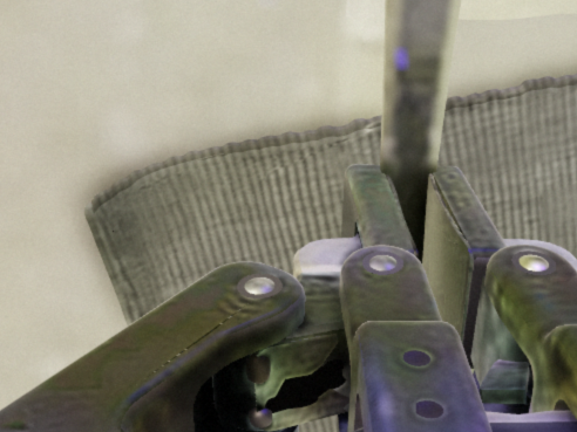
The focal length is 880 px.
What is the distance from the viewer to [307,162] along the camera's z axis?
27.4cm

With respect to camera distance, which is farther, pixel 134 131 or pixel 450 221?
pixel 134 131

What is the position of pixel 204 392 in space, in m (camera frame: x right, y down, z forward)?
(-0.012, 0.026, 0.128)

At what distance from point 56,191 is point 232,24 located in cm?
7.6

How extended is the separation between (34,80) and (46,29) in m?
0.016

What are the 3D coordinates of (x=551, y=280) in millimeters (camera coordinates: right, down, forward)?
(37, 9, 124)

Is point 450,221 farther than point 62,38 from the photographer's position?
No

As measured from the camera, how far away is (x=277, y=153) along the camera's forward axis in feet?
0.892

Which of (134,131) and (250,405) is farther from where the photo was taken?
(134,131)

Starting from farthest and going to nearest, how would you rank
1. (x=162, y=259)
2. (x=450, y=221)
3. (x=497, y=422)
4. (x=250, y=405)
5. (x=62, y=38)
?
(x=162, y=259)
(x=62, y=38)
(x=450, y=221)
(x=250, y=405)
(x=497, y=422)

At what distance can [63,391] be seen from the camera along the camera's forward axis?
9.8cm

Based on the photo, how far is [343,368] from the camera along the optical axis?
4.94 inches

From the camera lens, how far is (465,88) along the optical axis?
0.273 metres

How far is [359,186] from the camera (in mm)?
157

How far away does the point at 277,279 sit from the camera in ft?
0.401

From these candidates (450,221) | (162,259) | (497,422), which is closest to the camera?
(497,422)

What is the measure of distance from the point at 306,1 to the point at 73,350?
14.0cm

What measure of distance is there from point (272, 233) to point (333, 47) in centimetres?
6.2

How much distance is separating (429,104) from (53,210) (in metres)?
0.156

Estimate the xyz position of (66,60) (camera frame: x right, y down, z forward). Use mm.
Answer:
(-65, -46, 258)

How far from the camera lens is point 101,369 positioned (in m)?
0.102

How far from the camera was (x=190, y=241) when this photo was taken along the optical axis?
28.2 centimetres

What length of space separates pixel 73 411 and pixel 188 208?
18.4 cm
